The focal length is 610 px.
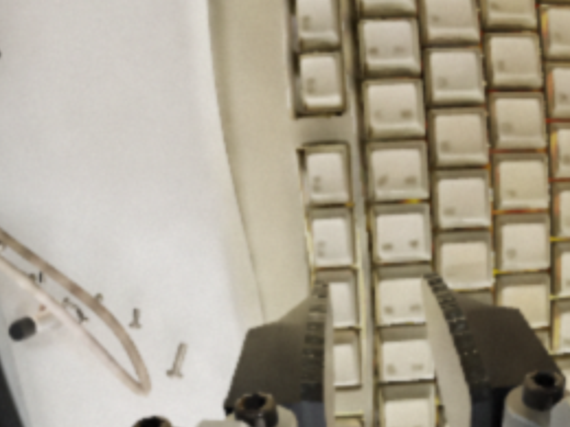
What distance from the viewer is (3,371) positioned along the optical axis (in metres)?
0.201

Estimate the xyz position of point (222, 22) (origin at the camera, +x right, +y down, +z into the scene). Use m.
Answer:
(-0.019, -0.059, 0.181)

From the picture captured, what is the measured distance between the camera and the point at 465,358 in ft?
0.278

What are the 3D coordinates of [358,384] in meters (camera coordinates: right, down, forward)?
(0.023, 0.054, 0.185)

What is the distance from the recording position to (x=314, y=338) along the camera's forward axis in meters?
0.093

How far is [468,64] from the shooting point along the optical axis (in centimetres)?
17.0

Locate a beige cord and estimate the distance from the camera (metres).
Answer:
[145, 384], 0.185 metres

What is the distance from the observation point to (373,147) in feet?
0.571

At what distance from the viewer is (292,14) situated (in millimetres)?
187

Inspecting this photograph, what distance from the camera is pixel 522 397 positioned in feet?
0.228

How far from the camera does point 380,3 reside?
0.170m
